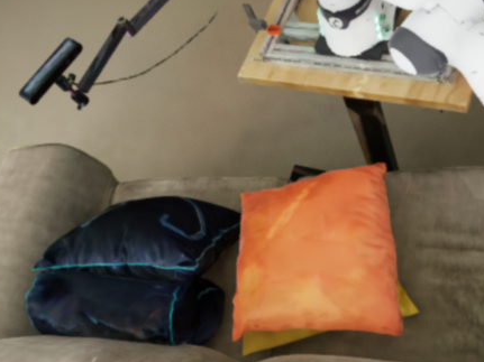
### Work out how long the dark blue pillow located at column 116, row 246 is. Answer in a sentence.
It's 0.42 meters long.

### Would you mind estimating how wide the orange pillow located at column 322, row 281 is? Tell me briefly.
Approximately 0.36 meters.

